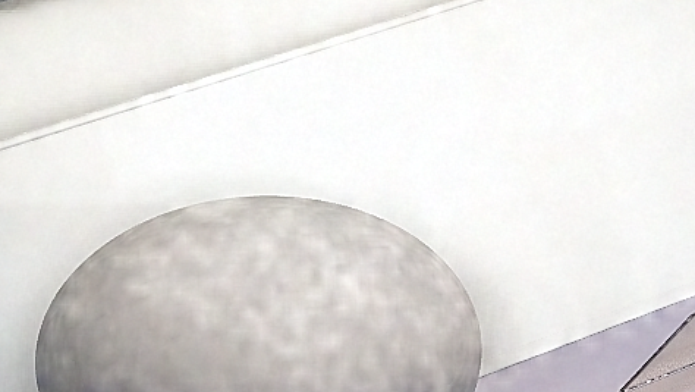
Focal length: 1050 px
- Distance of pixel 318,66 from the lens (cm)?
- 20.5 centimeters
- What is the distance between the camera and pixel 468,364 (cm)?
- 15.1 centimeters
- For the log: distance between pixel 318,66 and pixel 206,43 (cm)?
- 2.7 centimeters
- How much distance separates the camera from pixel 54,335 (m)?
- 0.149 meters
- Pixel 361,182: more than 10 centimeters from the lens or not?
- yes
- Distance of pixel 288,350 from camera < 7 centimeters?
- no
